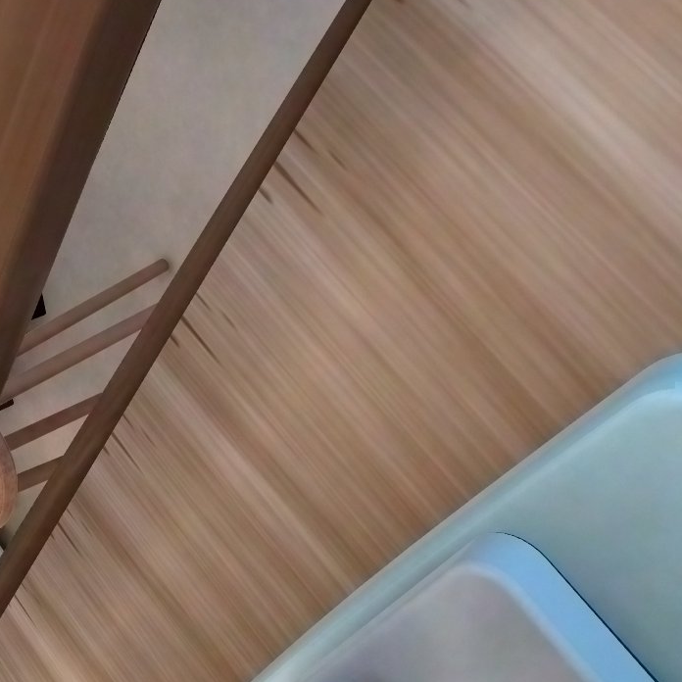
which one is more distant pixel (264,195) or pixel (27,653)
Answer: My answer is pixel (27,653).
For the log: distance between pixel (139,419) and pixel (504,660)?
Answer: Estimated: 22.6 cm.
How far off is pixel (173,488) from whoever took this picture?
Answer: Close to 36.3 cm.
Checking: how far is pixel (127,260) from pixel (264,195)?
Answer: Somewhere around 120.4 cm.
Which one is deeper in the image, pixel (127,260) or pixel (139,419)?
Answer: Pixel (127,260) sits farther back.
